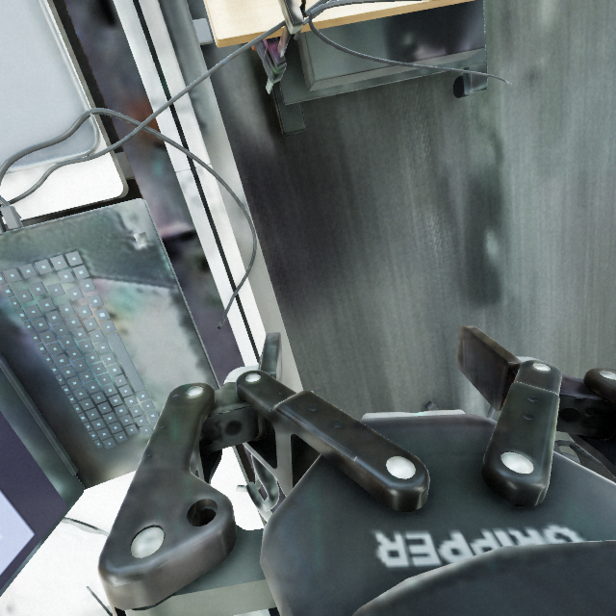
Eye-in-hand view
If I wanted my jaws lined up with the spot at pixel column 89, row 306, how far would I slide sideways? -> left 326 mm
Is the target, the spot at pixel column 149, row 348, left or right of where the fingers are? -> left
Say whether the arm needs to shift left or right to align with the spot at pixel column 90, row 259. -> left
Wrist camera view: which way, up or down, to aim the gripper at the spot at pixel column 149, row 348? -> down
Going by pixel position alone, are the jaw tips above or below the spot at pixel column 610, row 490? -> above
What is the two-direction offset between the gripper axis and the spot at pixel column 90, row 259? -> left 314 mm / down 21 mm
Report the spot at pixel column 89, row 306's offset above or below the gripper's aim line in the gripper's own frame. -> down 86 mm
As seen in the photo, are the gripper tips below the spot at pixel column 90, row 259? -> yes
